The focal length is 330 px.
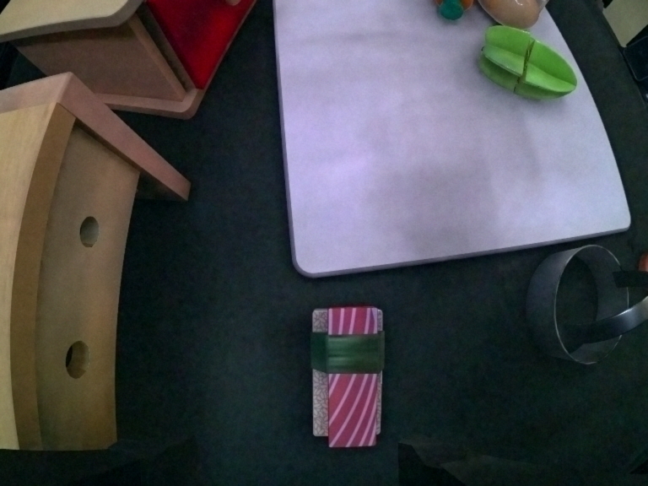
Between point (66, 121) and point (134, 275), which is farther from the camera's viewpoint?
point (134, 275)

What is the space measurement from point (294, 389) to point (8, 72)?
455 millimetres

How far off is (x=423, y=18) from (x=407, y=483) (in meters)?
0.292

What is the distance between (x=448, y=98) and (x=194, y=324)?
0.226 m

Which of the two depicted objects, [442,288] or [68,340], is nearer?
[68,340]

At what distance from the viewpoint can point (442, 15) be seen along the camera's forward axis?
0.210 metres

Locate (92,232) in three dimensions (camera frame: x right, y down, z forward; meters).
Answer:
(-0.100, -0.005, 0.119)

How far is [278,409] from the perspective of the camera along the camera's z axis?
18.3 centimetres

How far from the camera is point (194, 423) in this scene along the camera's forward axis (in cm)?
18.1

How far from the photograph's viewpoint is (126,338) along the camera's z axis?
0.618 ft

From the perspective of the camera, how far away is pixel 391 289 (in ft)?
0.638

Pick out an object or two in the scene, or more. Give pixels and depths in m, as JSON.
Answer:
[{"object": "green toy star fruit", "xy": [506, 58], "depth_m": 0.179}, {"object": "metal biscuit cutter", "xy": [611, 291], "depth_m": 0.177}]

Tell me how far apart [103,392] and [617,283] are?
31.8 cm

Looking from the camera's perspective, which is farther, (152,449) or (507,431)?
(507,431)

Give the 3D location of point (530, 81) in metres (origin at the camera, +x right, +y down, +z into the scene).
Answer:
(0.141, -0.111, 0.178)

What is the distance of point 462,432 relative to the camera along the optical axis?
180mm

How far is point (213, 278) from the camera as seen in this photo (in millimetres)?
195

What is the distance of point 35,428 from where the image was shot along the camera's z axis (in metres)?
0.069
